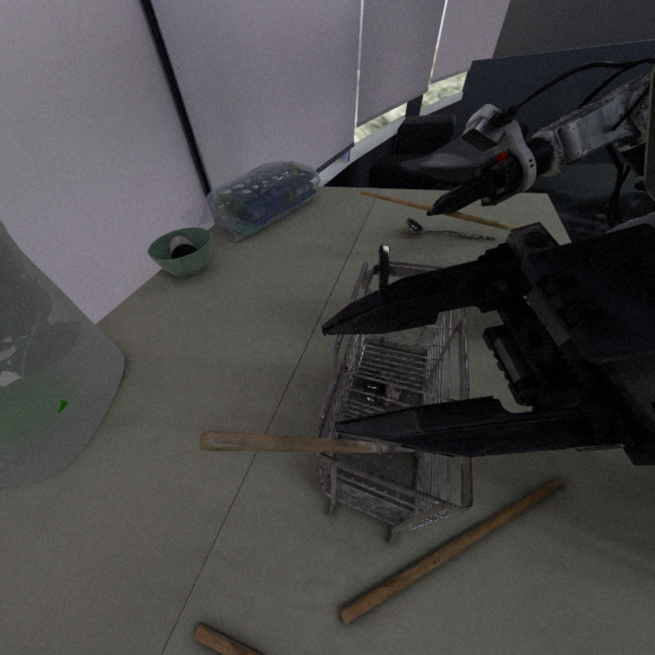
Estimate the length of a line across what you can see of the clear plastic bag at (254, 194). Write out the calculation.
True span ~ 14.1 cm
Edge pixels: (244, 174), (270, 225)
Span in the image = sqrt((270 - 244)**2 + (225 - 174)**2) = 57 px
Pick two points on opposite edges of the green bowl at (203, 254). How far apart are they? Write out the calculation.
True span ~ 12.9 cm
Edge pixels: (147, 252), (211, 252)
Span in the image = 211 - 147 = 64 px
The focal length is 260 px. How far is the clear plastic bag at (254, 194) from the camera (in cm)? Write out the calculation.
Distance from the camera = focal length * true span / span in the image = 260 * 14.1 / 57 = 64.3 cm
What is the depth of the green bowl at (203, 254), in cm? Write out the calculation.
Distance from the camera = focal length * true span / span in the image = 260 * 12.9 / 64 = 52.4 cm
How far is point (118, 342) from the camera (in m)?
0.447
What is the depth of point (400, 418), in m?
0.086
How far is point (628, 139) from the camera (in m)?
0.315
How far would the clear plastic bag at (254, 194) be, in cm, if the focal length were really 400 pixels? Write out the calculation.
Distance from the camera = focal length * true span / span in the image = 400 * 14.1 / 57 = 98.9 cm
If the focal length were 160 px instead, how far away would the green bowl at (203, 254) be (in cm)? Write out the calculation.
Distance from the camera = focal length * true span / span in the image = 160 * 12.9 / 64 = 32.2 cm
